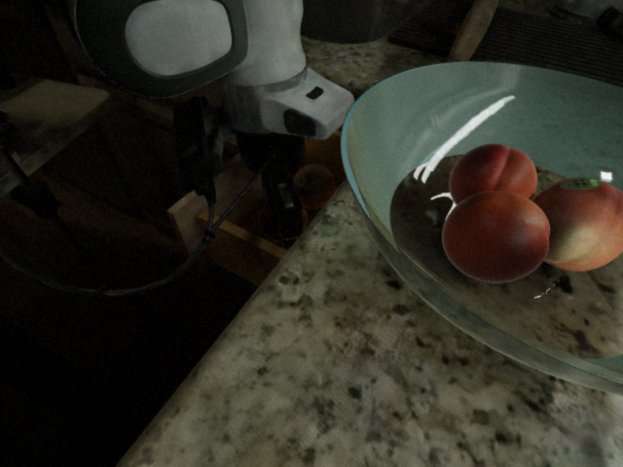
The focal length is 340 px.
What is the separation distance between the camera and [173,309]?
1242mm

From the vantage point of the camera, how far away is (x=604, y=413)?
21.4 cm

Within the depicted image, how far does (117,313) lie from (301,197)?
3.389ft

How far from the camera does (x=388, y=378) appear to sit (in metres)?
0.223

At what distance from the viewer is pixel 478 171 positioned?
10.53 inches

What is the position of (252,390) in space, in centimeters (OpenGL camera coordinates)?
(-3.7, -9.8, -21.5)

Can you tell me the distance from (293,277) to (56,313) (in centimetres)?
132.0

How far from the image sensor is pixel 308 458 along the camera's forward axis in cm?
19.3

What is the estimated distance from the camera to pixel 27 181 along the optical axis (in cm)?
42.1

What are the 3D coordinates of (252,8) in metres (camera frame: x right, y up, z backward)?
(-0.044, 0.167, -0.255)

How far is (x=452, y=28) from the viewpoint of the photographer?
58.4 cm

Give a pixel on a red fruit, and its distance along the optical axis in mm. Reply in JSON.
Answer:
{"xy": [480, 251], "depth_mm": 228}

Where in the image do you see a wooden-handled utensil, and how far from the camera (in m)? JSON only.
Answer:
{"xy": [481, 22], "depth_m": 0.525}

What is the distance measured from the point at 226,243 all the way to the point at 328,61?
12.76 inches

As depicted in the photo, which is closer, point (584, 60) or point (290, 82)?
point (290, 82)

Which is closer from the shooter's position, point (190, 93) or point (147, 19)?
point (147, 19)

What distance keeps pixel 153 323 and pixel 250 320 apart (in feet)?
3.225

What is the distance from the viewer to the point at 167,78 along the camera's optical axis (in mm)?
243

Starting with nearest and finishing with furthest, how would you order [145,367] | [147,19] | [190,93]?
[147,19], [190,93], [145,367]
